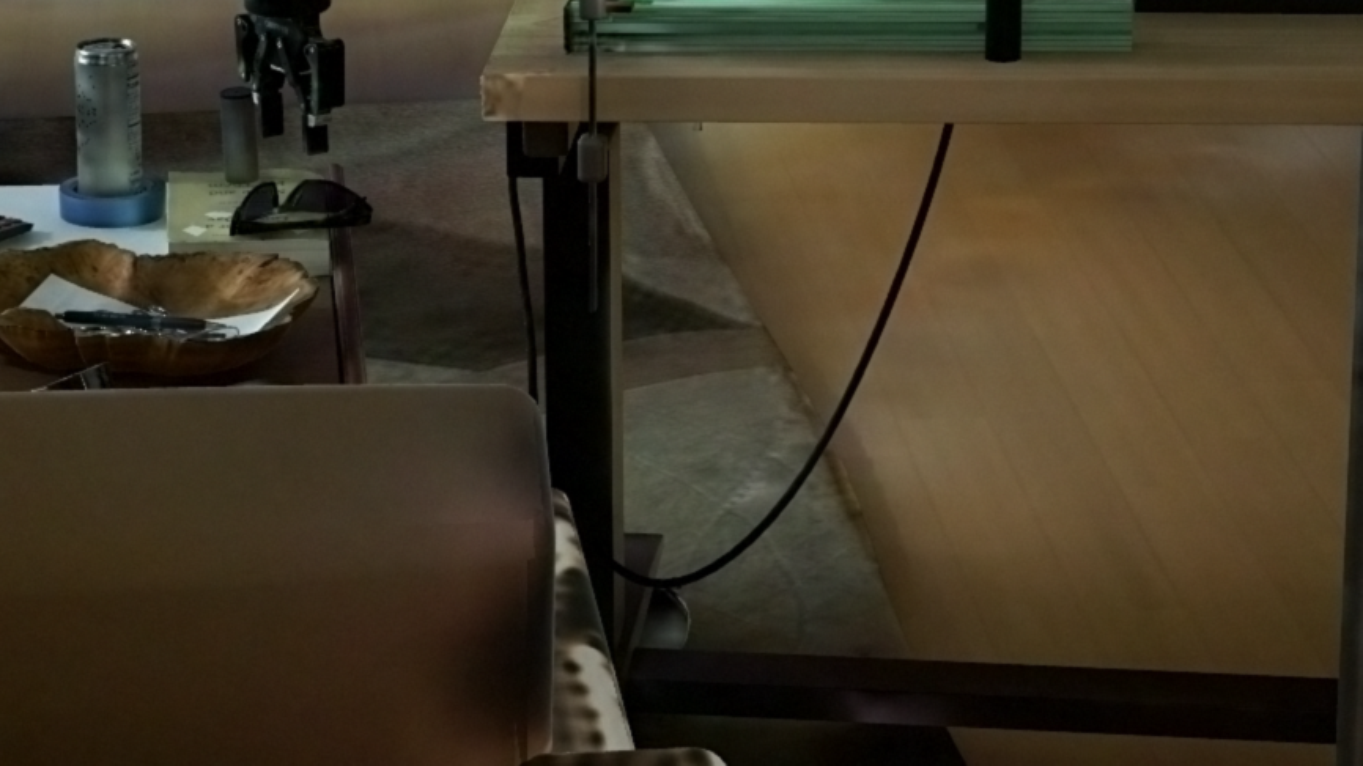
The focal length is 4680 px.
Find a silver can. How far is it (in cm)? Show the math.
Pixel: (110, 142)
Endpoints: (75, 118), (139, 117)
Size in pixels = √((139 − 75)² + (118 − 117)²) = 64 px
Actual size ≈ 5.6 cm
Distance = focal length × actual size ÷ size in pixels = 4680 × 5.6 ÷ 64 = 409.5 cm
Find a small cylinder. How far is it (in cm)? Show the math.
Pixel: (235, 143)
Endpoints: (236, 86), (242, 183)
Size in pixels = √((242 − 236)² + (183 − 86)²) = 97 px
Actual size ≈ 8.6 cm
Distance = focal length × actual size ÷ size in pixels = 4680 × 8.6 ÷ 97 = 414.9 cm
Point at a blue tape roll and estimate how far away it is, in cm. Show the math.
Pixel: (95, 214)
Endpoints: (59, 204), (166, 199)
Size in pixels = √((166 − 59)² + (204 − 199)²) = 107 px
Actual size ≈ 9.4 cm
Distance = focal length × actual size ÷ size in pixels = 4680 × 9.4 ÷ 107 = 411.1 cm
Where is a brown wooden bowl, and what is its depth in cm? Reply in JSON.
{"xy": [221, 287], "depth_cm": 386.4}
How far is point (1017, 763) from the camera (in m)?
4.022
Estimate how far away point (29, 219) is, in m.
4.154
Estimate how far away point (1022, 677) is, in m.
3.899
